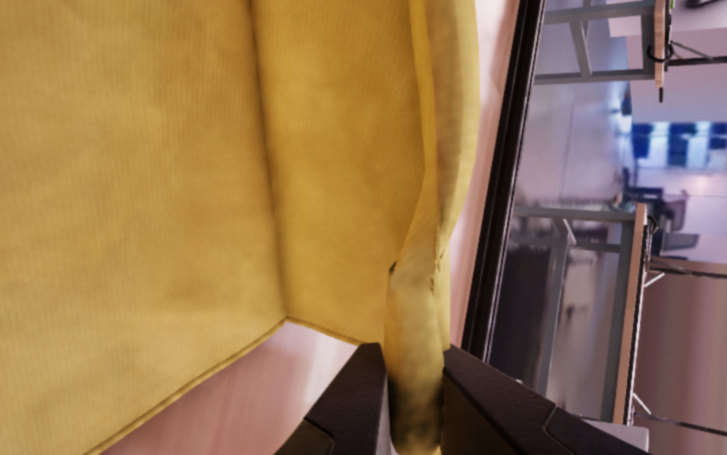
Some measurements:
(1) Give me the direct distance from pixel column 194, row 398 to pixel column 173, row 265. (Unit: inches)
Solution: That's roughly 2 inches.
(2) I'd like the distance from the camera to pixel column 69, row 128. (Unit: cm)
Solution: 14 centimetres, roughly.
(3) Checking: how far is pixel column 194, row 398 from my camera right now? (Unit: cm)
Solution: It's 19 centimetres away.
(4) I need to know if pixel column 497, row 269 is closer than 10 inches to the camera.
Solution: No
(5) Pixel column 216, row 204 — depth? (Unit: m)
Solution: 0.19 metres, roughly.
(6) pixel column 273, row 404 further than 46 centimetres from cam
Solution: No
